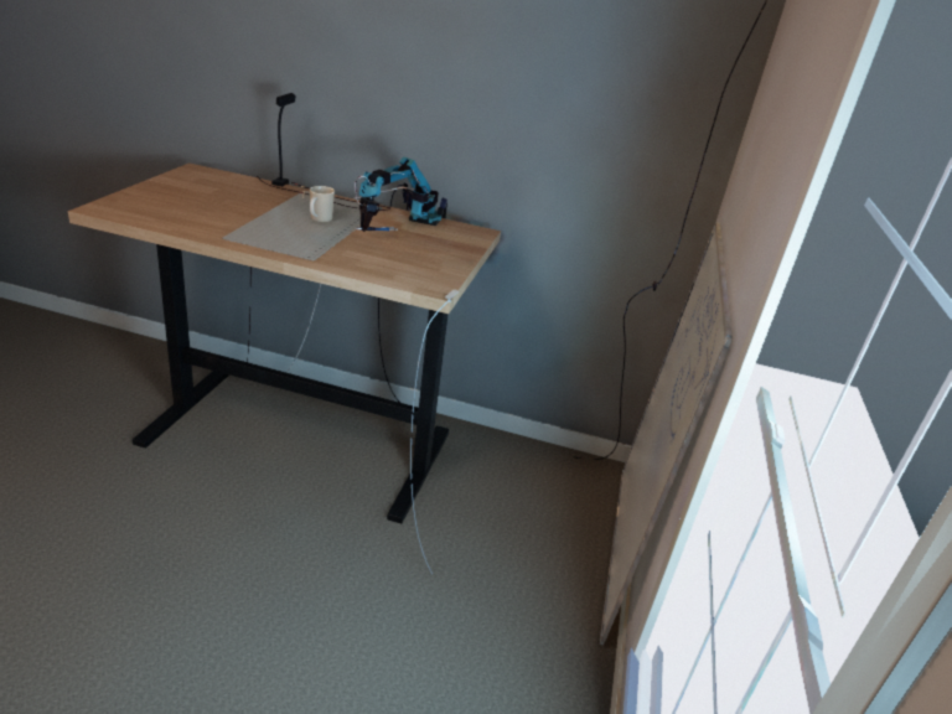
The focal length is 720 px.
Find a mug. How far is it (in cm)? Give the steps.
Location: (320, 203)
Endpoints: (322, 185), (322, 221)
Size in the image = 221 - 185 = 36 px
True size: about 12.3 cm
Distance = focal length * true size / size in the image = 720 * 12.3 / 36 = 246.0 cm
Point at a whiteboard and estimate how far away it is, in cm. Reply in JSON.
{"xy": [688, 365], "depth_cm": 204.6}
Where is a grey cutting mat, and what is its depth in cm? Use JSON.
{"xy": [286, 222], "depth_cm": 231.2}
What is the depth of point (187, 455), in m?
2.626
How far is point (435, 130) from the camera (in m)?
2.516
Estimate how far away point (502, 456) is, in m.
2.872
